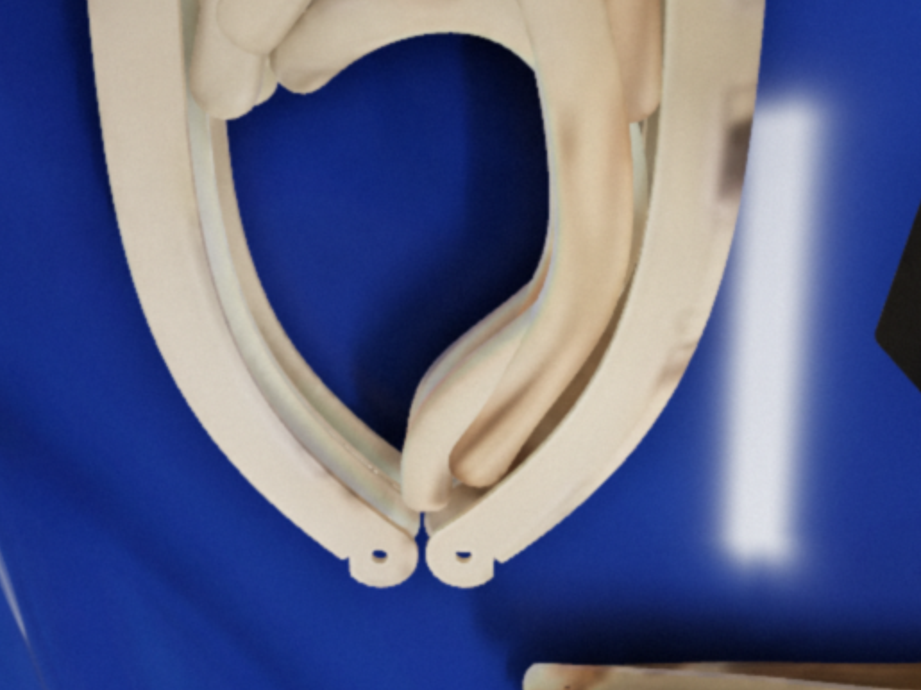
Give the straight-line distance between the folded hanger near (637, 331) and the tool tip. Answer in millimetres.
I'd put it at 34 millimetres.
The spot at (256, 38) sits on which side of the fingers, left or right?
I'd say left.
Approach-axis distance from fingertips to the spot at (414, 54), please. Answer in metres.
About 0.038 metres along the axis.
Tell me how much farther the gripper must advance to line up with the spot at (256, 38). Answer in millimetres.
The spot at (256, 38) is 19 millimetres ahead.
